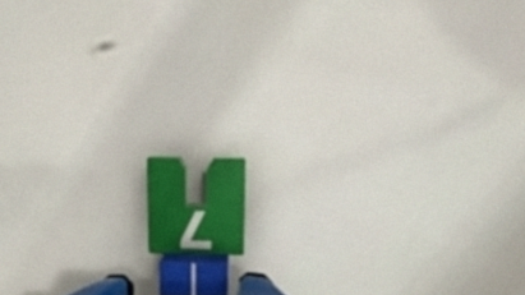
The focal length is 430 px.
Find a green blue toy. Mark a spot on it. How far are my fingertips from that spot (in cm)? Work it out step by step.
Where the fingertips would meet: at (182, 287), depth ~ 12.9 cm
Green blue toy: at (219, 224), depth ~ 14.2 cm
Ahead = object depth - fingertip depth = 14.2 - 12.9 = 1.3 cm
Right of the fingertips ~ 1.1 cm
Down from the fingertips ~ -1.7 cm
Straight-line distance = sqrt(ahead**2 + right**2 + down**2) = sqrt(1.3**2 + 1.1**2 + (-1.7)**2) = 2.4 cm
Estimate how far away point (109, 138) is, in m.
0.15
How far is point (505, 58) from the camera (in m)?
0.14
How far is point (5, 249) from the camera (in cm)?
16.1
